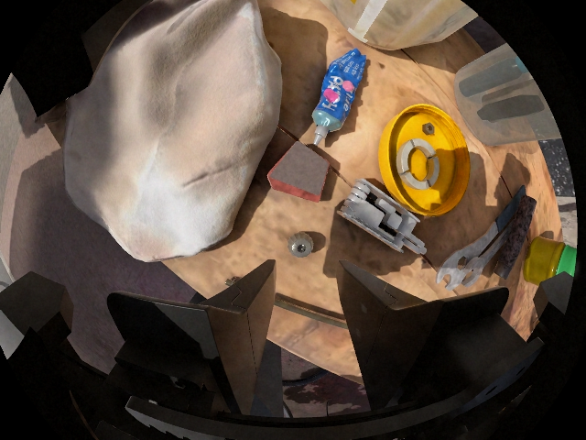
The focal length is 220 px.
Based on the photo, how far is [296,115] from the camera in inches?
5.88

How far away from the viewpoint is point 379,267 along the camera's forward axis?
0.17 meters

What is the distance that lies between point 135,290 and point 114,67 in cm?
145.7

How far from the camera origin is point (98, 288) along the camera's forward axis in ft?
3.56

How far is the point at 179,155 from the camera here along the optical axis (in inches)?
4.70

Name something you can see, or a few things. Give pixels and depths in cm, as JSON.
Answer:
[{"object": "flat wrench", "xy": [448, 263], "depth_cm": 17.3}, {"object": "mottled dark cylinder", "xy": [504, 259], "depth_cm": 16.4}, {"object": "blue squeezed tube", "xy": [334, 93], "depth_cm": 13.7}, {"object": "skewer end nut", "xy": [295, 243], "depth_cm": 14.8}, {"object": "silver double open end wrench", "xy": [478, 266], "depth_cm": 17.0}]

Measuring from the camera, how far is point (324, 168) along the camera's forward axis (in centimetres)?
14.4

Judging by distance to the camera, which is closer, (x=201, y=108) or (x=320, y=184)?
(x=201, y=108)

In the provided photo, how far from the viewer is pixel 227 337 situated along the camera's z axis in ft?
0.14

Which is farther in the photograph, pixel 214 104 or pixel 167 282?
pixel 167 282

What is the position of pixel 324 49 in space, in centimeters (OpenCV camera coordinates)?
(2.6, -14.0, 14.2)

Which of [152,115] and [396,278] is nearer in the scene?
[152,115]

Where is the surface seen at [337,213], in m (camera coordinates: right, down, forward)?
(0.033, -0.005, 0.159)

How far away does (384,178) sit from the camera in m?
0.15

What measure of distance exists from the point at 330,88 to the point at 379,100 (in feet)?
0.15

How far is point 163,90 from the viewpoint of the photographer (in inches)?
4.06

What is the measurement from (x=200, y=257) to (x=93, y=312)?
1887 mm

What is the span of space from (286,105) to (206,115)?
63 millimetres
